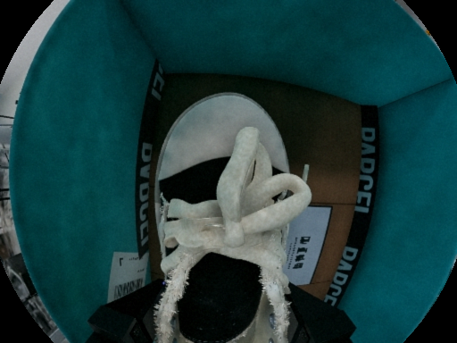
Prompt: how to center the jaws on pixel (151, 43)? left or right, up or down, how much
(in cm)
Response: 6.6 cm left; 18.3 cm up

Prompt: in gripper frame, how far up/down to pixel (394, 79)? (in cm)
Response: 15.9 cm up

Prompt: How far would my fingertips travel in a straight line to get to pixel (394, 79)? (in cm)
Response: About 23.1 cm

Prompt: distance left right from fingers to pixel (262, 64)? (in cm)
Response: 3.8 cm right

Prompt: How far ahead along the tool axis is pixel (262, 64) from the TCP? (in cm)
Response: About 6.8 cm

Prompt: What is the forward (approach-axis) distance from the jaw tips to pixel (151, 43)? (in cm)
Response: About 3.6 cm

